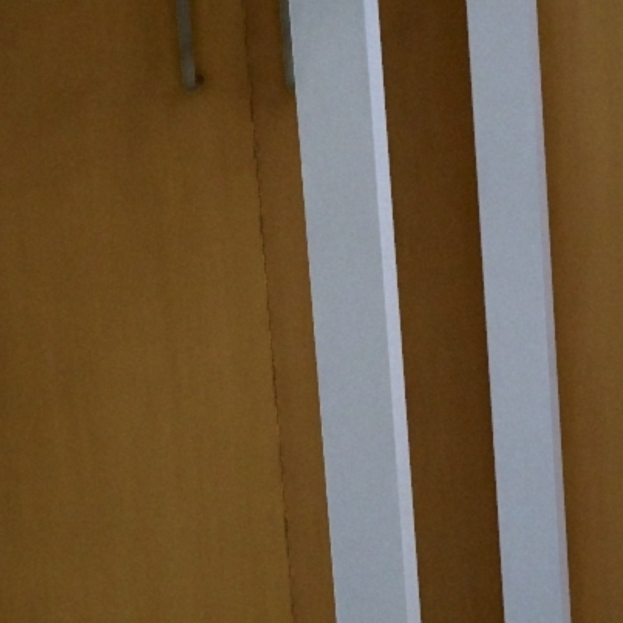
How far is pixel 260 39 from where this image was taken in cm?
272.4

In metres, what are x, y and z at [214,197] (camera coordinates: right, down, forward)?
(-0.066, -0.077, 2.770)

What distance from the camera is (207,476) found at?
111.90 inches

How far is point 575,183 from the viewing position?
8.898 ft

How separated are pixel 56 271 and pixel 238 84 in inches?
7.58

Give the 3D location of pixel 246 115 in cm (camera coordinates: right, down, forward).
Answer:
(-4.3, -13.1, 274.5)

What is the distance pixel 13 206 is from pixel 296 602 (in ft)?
1.119

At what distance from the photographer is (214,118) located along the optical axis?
2750mm

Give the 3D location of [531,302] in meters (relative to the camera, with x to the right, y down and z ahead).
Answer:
(0.143, -0.006, 2.680)

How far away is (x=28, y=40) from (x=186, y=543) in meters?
0.374

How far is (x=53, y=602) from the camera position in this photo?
290.1cm

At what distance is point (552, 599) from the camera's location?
9.024 feet

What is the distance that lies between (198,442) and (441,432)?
0.172 meters

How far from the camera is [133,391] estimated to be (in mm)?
2832

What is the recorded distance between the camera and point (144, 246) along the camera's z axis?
2.793m

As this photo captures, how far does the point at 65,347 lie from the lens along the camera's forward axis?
9.289 feet

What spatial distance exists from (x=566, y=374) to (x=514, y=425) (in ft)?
0.227

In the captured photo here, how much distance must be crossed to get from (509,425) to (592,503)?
111 millimetres
